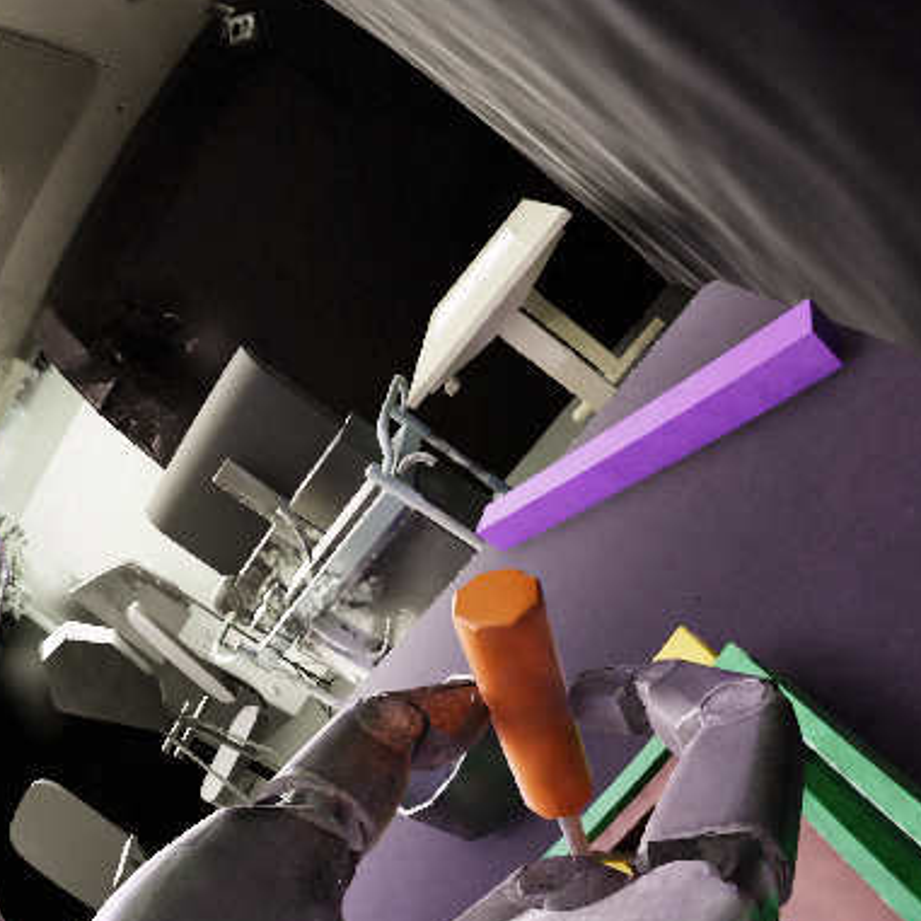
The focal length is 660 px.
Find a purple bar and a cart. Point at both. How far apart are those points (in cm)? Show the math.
Purple bar: at (644, 436), depth ≈ 42.8 cm
Cart: at (284, 552), depth ≈ 152.2 cm
Difference in the image plane ≈ 76.1 cm
Depth difference = 152.2 − 42.8 = 109.4 cm
Straight-line distance = √(difference in the image plane² + depth difference²) = √(76.1² + 109.4²) = 133.3 cm
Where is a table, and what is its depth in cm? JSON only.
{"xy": [520, 264], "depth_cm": 151.6}
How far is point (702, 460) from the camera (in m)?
0.411
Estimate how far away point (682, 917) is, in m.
0.054
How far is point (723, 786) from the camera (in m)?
0.080
